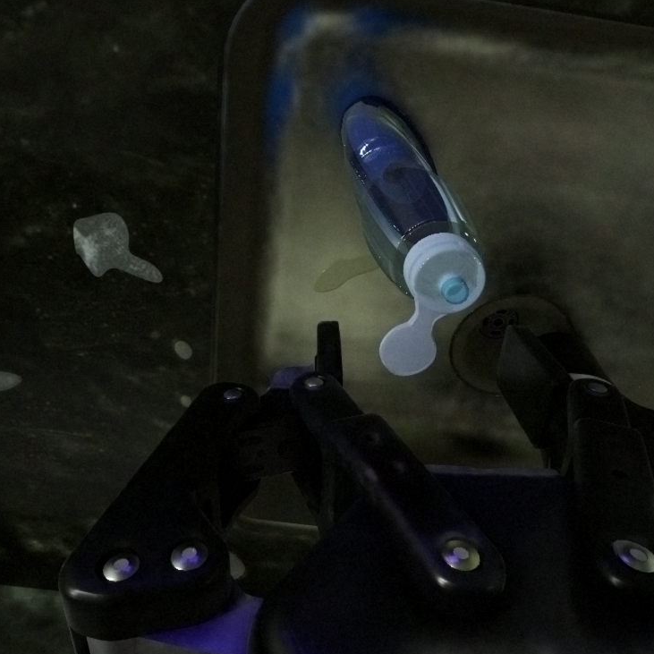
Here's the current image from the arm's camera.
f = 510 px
What's the z-distance of the surface at (125,31) from the camera? 9.3 inches
From the camera, how far is the surface at (171,494)? 3.4 inches
Which is further into the scene, the surface at (84,180) or the surface at (287,386)? The surface at (84,180)
Guess how far the surface at (630,29) is from the lens. 11.3 inches
